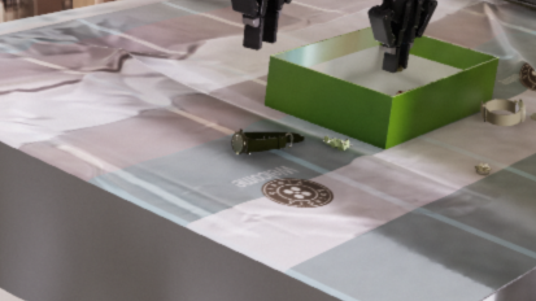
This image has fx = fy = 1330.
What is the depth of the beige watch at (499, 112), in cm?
187.4
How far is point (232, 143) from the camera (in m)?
1.662
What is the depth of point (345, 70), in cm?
197.3
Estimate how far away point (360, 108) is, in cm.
173.3
